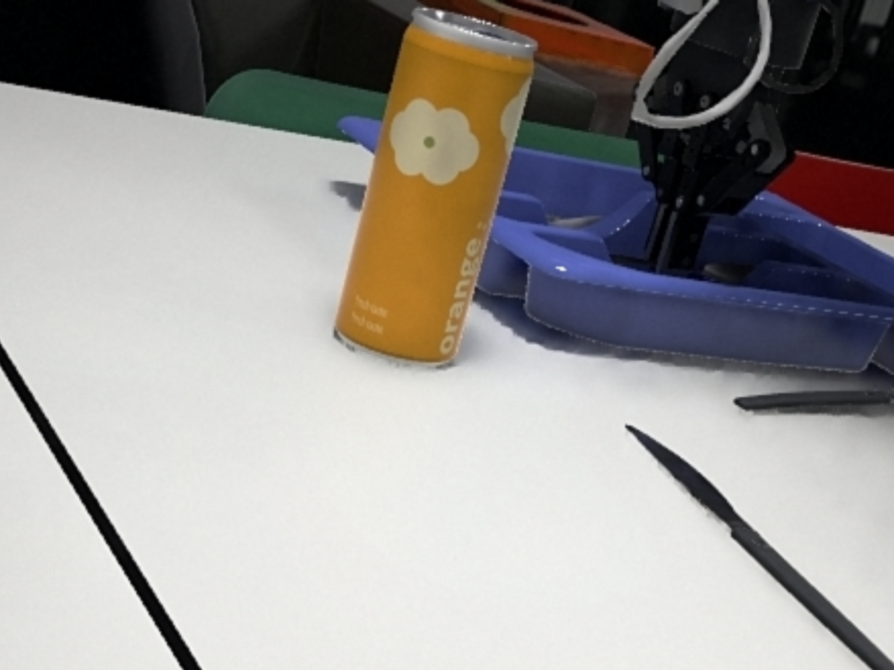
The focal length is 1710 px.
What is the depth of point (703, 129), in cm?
93.2
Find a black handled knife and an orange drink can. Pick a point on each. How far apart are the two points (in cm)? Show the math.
Black handled knife: pixel (850, 640), depth ≈ 59.8 cm
Orange drink can: pixel (477, 70), depth ≈ 71.0 cm
Offset in the image plane ≈ 26.4 cm
Depth offset = 71.0 − 59.8 = 11.2 cm
Total distance = √(offset in the image plane² + depth offset²) = √(26.4² + 11.2²) = 28.7 cm
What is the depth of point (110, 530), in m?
0.53
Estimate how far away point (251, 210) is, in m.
0.94
